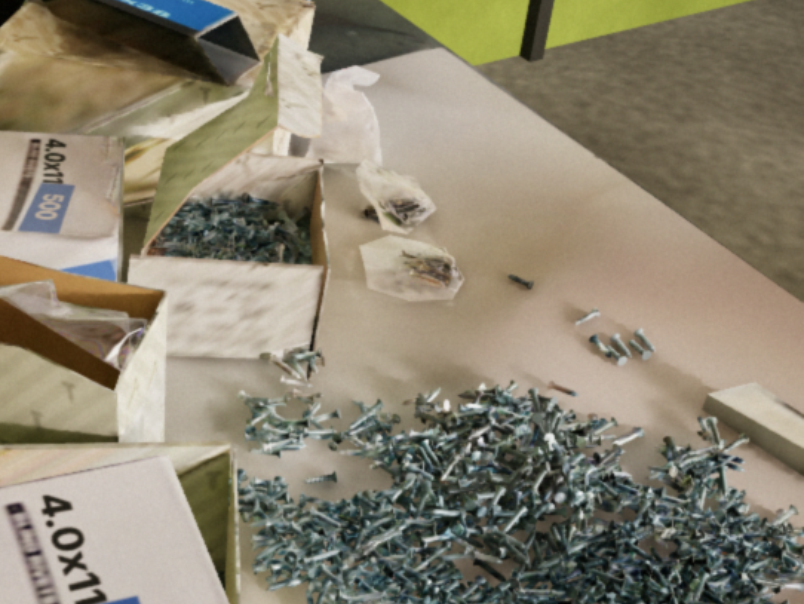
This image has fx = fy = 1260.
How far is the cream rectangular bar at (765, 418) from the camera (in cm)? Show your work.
Physical span ~ 3.2 cm
Edge pixels: (750, 442), (780, 398)
Span in the image = sqrt((780 - 750)**2 + (442 - 398)**2) = 53 px
Depth = focal length * physical span / span in the image = 1260 * 3.2 / 53 = 76.1 cm
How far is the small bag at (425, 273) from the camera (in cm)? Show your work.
Physical span ~ 7.2 cm
Edge pixels: (362, 259), (462, 282)
Span in the image = sqrt((462 - 362)**2 + (282 - 259)**2) = 103 px
Depth = focal length * physical span / span in the image = 1260 * 7.2 / 103 = 88.1 cm
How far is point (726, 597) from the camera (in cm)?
65.8
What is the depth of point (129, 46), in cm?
84.3
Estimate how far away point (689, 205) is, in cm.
253.6
